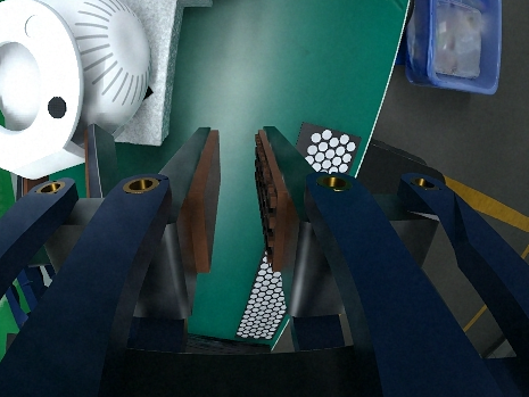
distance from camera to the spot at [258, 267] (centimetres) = 33.9
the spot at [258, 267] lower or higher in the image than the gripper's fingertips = lower
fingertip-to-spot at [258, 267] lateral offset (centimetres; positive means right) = +2.6
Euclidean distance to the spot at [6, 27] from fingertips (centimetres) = 12.4
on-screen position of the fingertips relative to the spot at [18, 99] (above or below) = below
